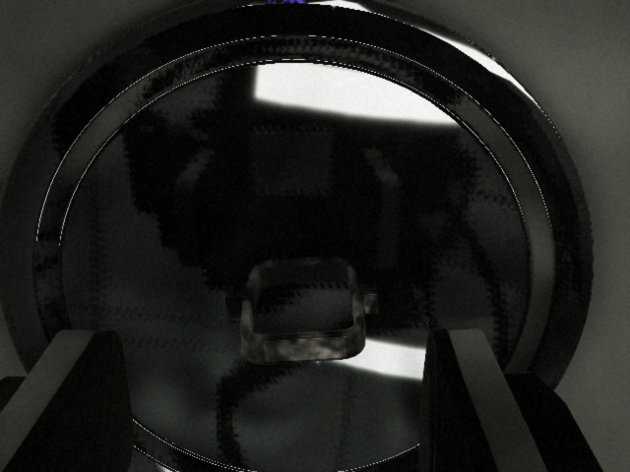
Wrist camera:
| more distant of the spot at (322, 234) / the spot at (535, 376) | the spot at (322, 234) |
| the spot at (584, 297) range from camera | 11 centimetres |
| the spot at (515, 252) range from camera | 11 centimetres |
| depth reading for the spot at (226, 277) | 11 centimetres |
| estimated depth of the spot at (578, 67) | 10 centimetres |
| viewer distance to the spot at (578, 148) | 10 centimetres |
